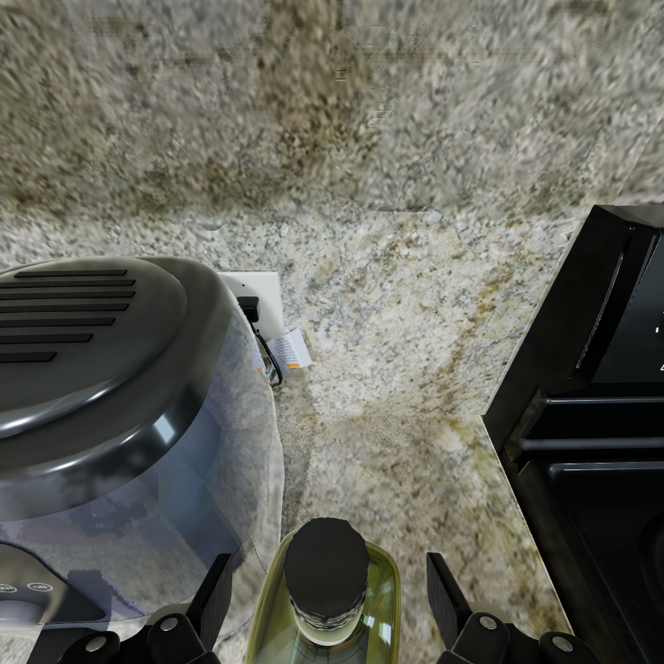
The approach depth from the fingertips to the spot at (198, 509) is about 2.7 cm.
For the fingertips to be even with the spot at (23, 96), the arm must advance 6.2 cm.
The gripper is lined up with the spot at (198, 509) once it moves 7.6 cm left and 1.1 cm up.
The spot at (410, 283) is located 27.3 cm from the end effector's fingertips.
The gripper, to aim squarely at the spot at (23, 96), must move in the image up.
